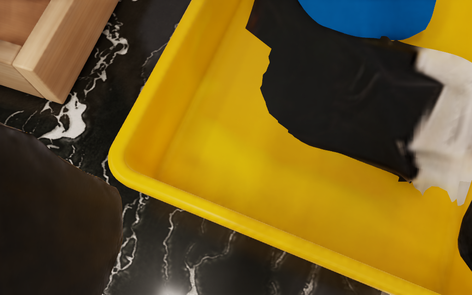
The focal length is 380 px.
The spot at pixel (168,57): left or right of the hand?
Left
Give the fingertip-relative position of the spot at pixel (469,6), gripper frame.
Right 19.9 cm; up 1.4 cm; forward 29.8 cm
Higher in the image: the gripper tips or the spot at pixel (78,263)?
The gripper tips
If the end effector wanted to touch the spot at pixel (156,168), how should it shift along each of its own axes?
Left 7.1 cm; down 9.2 cm; forward 18.5 cm
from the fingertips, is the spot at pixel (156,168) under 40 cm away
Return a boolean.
True
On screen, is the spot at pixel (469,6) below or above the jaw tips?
Above
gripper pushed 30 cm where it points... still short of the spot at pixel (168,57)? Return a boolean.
False
